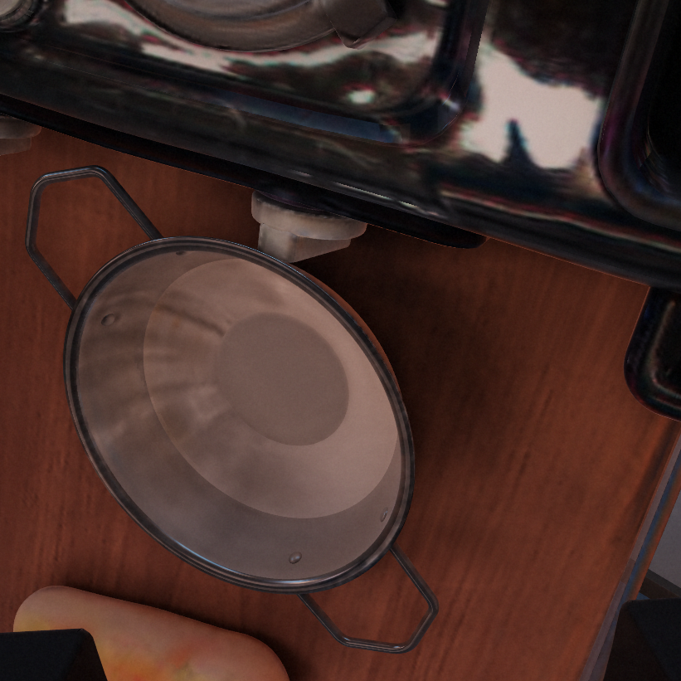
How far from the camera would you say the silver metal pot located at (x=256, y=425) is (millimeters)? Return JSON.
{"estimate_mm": 238}

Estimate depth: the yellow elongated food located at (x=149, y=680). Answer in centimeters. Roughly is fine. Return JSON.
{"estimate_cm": 25}

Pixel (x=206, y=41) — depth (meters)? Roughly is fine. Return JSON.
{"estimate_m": 0.16}

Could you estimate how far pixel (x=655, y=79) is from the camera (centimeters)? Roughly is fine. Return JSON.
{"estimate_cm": 16}

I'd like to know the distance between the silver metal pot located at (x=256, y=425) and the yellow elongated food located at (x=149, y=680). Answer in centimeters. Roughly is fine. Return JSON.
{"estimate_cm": 9}

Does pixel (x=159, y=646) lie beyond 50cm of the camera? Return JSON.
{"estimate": false}

